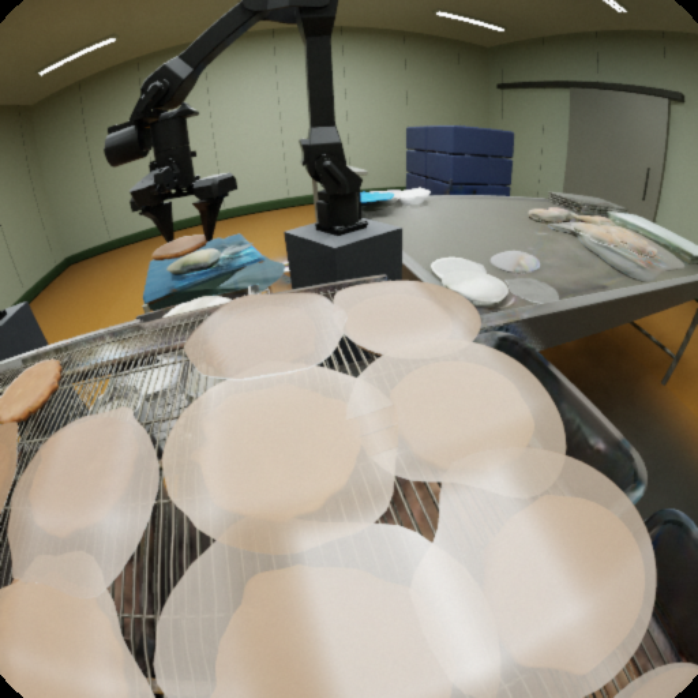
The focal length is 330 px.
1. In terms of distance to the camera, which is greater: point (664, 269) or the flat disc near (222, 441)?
Point (664, 269)
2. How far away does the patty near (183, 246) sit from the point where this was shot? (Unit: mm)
441 millimetres
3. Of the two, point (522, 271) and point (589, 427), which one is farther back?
Point (522, 271)
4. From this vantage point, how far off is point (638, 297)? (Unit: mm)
662 millimetres
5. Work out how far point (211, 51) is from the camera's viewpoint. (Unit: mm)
293 millimetres
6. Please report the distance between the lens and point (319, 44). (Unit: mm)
317 millimetres
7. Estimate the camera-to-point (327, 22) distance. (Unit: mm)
290 millimetres
